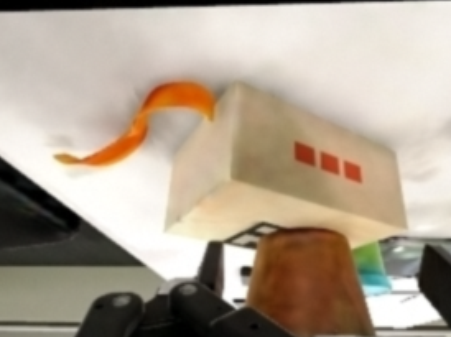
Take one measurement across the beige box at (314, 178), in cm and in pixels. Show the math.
Physical size ≈ 15.5 cm
Edges: (177, 152), (402, 195)
Size in the image = √((402 - 177)² + (195 - 152)²) = 229 px
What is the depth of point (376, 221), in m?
0.220
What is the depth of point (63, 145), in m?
0.260
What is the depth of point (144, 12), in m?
0.160
